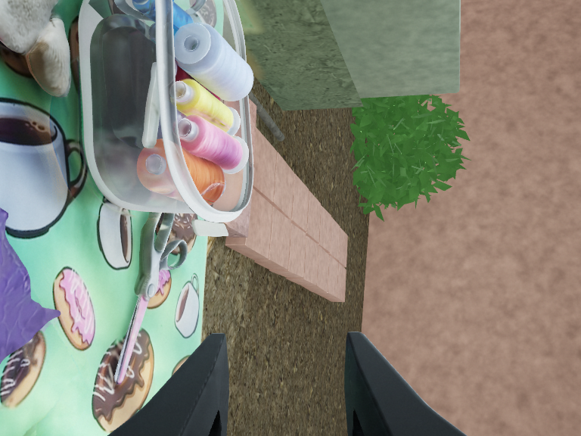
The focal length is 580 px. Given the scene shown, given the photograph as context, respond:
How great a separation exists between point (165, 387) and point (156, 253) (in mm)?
307

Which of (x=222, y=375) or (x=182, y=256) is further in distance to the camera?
(x=182, y=256)

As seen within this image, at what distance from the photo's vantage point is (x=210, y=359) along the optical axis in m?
0.10

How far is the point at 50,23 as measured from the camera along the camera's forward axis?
292 millimetres

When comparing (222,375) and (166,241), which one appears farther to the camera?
(166,241)

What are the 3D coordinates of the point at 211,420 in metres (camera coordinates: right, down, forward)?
(-0.013, 0.033, 0.094)

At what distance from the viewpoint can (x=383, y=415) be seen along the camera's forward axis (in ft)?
0.25

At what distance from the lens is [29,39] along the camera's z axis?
0.28 m

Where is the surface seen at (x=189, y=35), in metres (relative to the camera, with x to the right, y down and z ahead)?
(-0.057, -0.102, 0.328)

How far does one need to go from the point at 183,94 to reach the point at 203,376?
25.3 cm

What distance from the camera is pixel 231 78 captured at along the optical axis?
0.35 meters

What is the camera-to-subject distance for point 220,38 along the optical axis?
0.33 meters

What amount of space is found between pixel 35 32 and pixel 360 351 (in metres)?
0.25

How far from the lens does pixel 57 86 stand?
0.29 m

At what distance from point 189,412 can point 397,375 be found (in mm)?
33

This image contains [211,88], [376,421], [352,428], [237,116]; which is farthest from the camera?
[237,116]

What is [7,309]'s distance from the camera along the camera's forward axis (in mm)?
270
